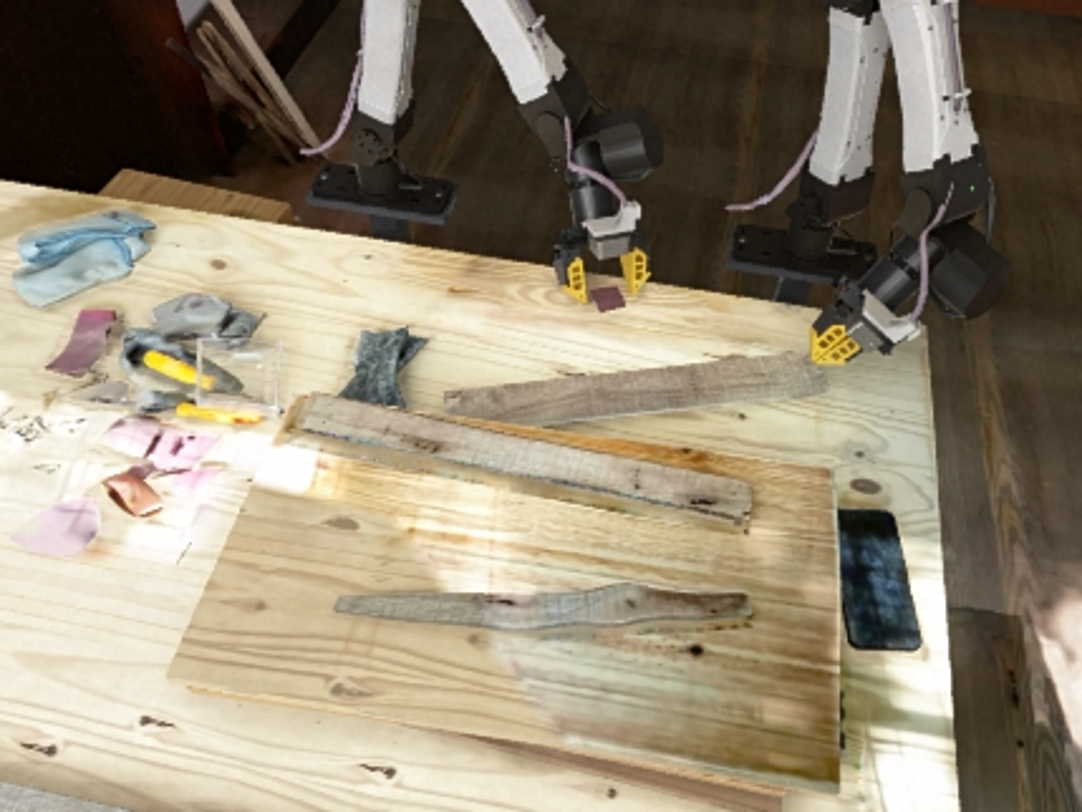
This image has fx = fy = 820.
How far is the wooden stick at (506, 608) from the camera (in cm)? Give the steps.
True size ≈ 37.2 cm
Edges: (350, 614), (749, 600)
Size in the image = sqrt((749 - 350)^2 + (614 - 600)^2) = 399 px
Distance = focal length * true size / size in the image = 820 * 37.2 / 399 = 76.5 cm
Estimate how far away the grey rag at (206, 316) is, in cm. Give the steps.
True size ≈ 13.9 cm
Edges: (149, 316), (256, 316)
Size in the image = 256 - 149 = 107 px
Distance = focal length * true size / size in the image = 820 * 13.9 / 107 = 106.5 cm
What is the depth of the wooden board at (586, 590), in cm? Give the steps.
True size ≈ 59.8 cm
Edges: (229, 531), (839, 633)
Size in the image = sqrt((839 - 229)^2 + (633 - 531)^2) = 618 px
Distance = focal length * true size / size in the image = 820 * 59.8 / 618 = 79.3 cm
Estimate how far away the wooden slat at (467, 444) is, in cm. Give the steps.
True size ≈ 47.4 cm
Edges: (310, 412), (751, 503)
Size in the image = sqrt((751 - 310)^2 + (503 - 412)^2) = 450 px
Distance = focal length * true size / size in the image = 820 * 47.4 / 450 = 86.4 cm
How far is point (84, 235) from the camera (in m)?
1.096
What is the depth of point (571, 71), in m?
0.984
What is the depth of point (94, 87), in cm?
202.1
